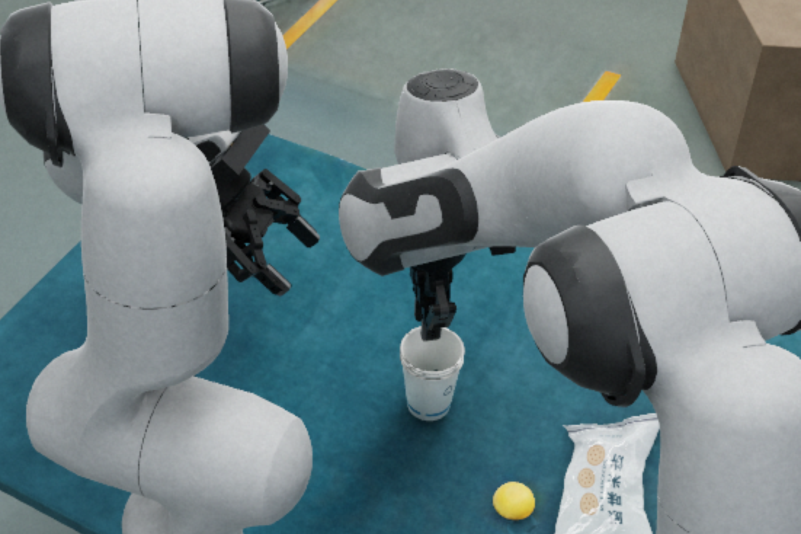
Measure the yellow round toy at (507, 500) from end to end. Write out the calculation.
Actual span ~ 4.7 cm
Endpoints: (492, 500), (534, 500)
Span in pixels = 534 - 492 = 42 px
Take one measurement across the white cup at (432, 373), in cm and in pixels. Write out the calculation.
Actual span ~ 6.1 cm
Endpoints: (404, 372), (457, 375)
Span in pixels = sqrt((457 - 404)**2 + (375 - 372)**2) = 53 px
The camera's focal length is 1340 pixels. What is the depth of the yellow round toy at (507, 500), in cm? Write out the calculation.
Depth = focal length * actual span / span in pixels = 1340 * 4.7 / 42 = 150.0 cm
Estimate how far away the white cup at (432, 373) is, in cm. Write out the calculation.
Depth = focal length * actual span / span in pixels = 1340 * 6.1 / 53 = 154.2 cm
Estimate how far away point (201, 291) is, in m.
1.000
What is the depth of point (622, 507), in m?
1.482
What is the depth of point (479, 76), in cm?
324.2
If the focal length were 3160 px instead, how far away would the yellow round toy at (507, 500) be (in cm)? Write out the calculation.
Depth = focal length * actual span / span in pixels = 3160 * 4.7 / 42 = 353.6 cm
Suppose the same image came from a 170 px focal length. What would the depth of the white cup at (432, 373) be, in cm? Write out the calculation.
Depth = focal length * actual span / span in pixels = 170 * 6.1 / 53 = 19.6 cm
